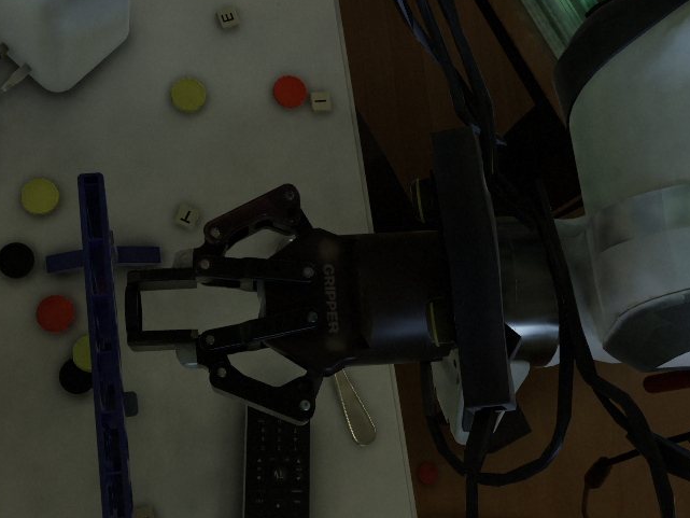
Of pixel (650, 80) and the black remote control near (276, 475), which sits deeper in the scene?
the black remote control near (276, 475)

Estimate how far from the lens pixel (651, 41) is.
16.2 inches

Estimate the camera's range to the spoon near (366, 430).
30.6 inches

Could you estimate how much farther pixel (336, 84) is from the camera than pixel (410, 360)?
14.5 inches

